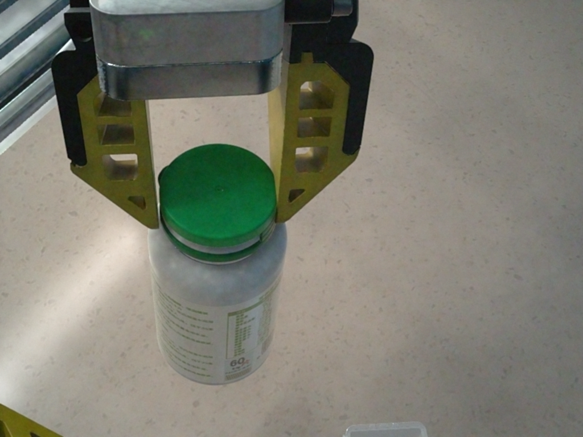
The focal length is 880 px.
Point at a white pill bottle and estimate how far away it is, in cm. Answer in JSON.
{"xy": [235, 293], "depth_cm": 30.4}
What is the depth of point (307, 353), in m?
0.46
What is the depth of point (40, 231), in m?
0.49
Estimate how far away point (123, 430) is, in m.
0.43
